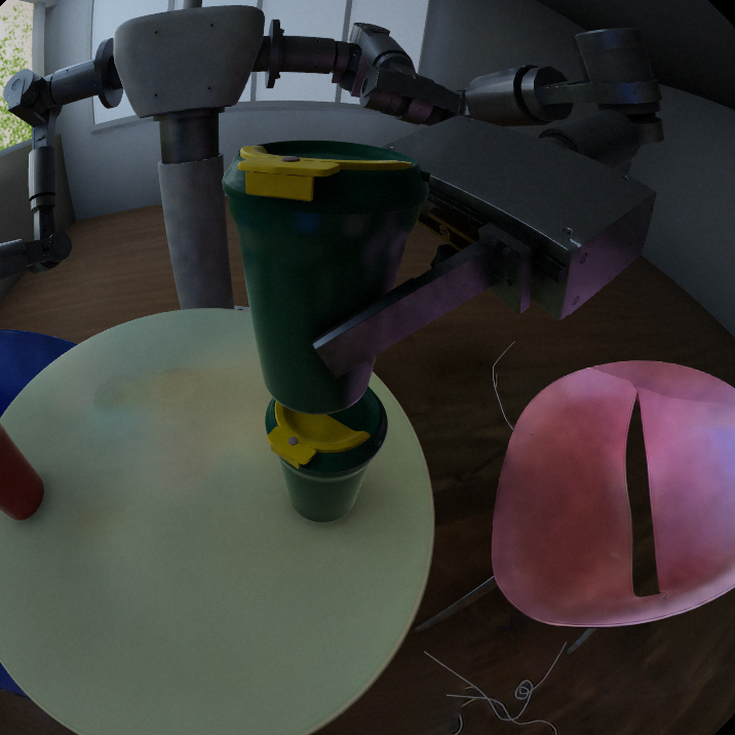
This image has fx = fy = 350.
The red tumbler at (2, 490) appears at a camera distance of 0.191 m.
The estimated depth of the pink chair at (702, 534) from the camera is 0.422 m.
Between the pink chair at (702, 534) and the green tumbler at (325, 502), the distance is 0.766 m.
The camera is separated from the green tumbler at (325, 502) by 0.268 m.
